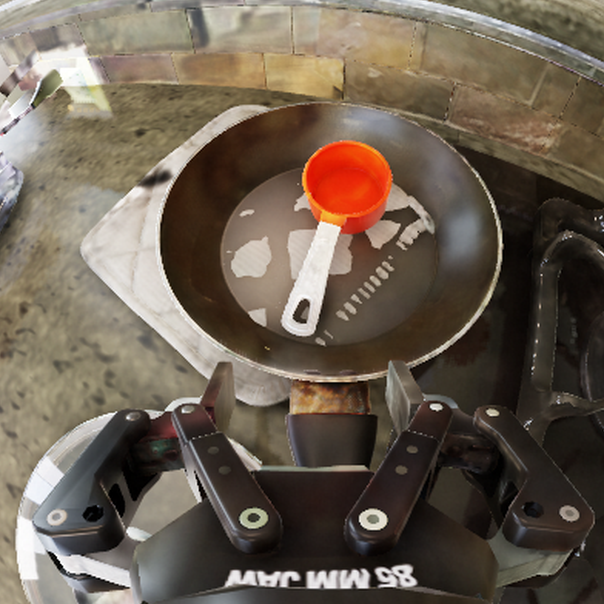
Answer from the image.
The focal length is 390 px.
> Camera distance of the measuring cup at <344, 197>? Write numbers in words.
twenty-five centimetres
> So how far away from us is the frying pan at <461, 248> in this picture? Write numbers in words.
twenty-three centimetres
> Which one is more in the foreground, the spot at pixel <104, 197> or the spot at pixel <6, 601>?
the spot at pixel <6, 601>
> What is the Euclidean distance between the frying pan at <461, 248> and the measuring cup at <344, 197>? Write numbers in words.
eight centimetres
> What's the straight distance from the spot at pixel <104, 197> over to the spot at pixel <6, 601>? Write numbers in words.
thirty-two centimetres
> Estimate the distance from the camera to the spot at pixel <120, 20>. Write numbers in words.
twenty-nine centimetres
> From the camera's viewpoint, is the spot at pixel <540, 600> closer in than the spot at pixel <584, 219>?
yes
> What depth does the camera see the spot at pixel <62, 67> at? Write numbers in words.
thirty-six centimetres
